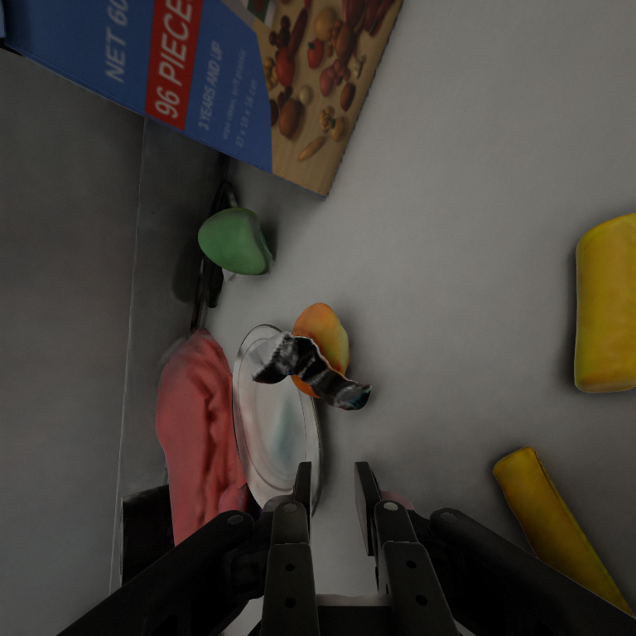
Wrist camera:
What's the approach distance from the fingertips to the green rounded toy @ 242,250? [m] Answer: About 0.078 metres.
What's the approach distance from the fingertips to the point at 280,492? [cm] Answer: Close to 7.4 centimetres.
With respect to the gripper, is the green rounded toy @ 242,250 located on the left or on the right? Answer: Left, as far as I can tell.
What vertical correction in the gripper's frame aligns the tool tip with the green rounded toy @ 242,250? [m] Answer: Move the gripper 0.154 metres up.
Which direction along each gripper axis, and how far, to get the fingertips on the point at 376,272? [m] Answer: The gripper should go 0.027 metres right, 0.116 metres up and 0.009 metres forward.
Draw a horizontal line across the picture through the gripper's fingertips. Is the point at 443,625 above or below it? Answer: The point at 443,625 appears below the gripper's fingertips in the picture.
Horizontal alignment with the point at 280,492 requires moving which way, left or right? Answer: Looks like left.
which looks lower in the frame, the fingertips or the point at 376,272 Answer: In the frame, the fingertips appear lower than the point at 376,272.
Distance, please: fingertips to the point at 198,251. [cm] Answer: 35.9 centimetres from the fingertips.
